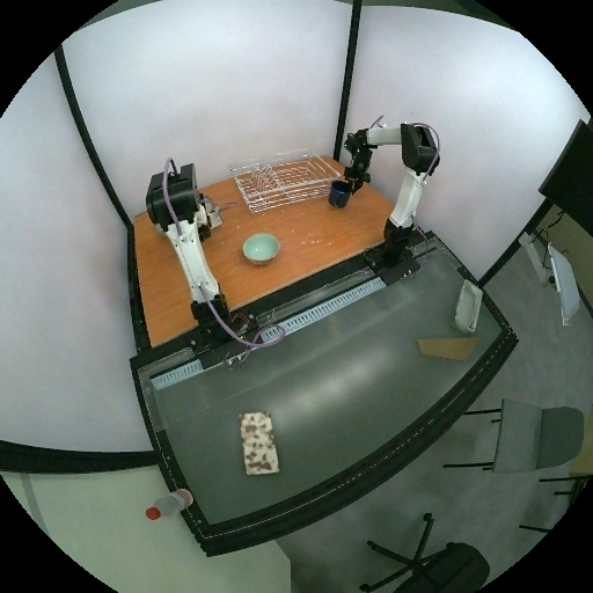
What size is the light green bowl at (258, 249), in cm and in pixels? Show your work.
Actual size ≈ 12.0 cm
Edges: (242, 248), (279, 248)
Size in pixels = 279 − 242 = 37 px
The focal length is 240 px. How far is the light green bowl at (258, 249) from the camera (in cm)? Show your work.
Distance = focal length × actual size / size in pixels = 240 × 12.0 / 37 = 77.8 cm
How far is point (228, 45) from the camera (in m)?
0.522
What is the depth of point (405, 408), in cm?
54.0
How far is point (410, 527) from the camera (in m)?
0.800
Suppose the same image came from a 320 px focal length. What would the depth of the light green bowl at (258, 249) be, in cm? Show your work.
Distance = focal length × actual size / size in pixels = 320 × 12.0 / 37 = 103.8 cm
